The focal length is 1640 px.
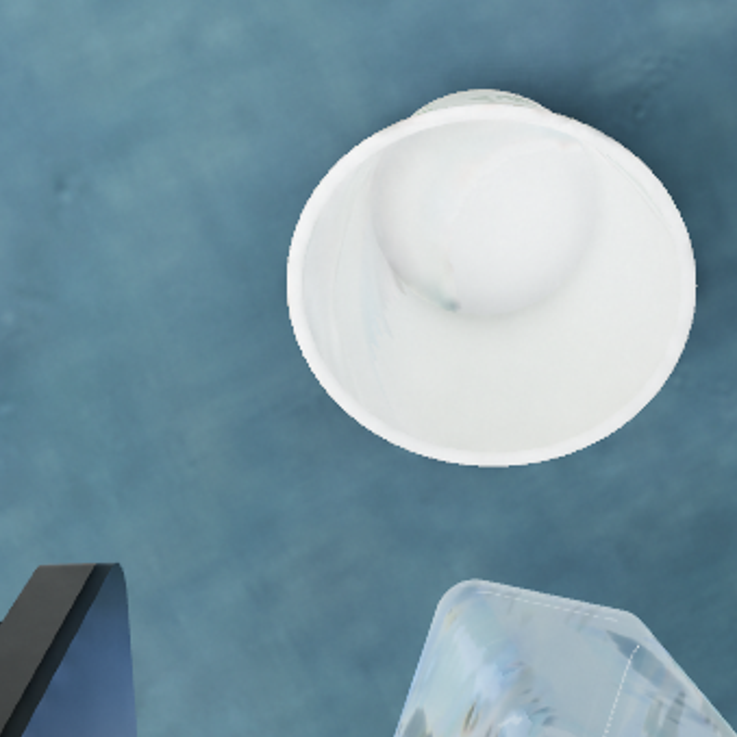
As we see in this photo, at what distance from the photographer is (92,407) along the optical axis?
0.402 meters

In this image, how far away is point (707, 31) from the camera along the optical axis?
14.53 inches

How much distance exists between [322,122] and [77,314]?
0.074 meters

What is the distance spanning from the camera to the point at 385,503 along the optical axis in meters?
0.404

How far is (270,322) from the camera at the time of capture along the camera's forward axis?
1.291 ft

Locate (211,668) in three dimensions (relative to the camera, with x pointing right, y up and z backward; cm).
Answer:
(-3.8, -7.3, -41.8)

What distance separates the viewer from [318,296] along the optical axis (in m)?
0.320

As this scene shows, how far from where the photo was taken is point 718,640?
409mm

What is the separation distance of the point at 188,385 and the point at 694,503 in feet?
0.412

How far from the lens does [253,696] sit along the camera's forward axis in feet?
1.377

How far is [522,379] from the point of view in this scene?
1.132ft

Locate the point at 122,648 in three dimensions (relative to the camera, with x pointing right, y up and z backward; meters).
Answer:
(-0.022, -0.025, -0.151)

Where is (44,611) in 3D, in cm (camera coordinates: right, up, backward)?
(-2.6, -2.0, -13.9)

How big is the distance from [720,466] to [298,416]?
103mm

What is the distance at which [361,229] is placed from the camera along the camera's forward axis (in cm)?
36.7

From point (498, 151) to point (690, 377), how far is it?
73mm

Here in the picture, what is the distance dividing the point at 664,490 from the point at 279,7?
0.485 feet
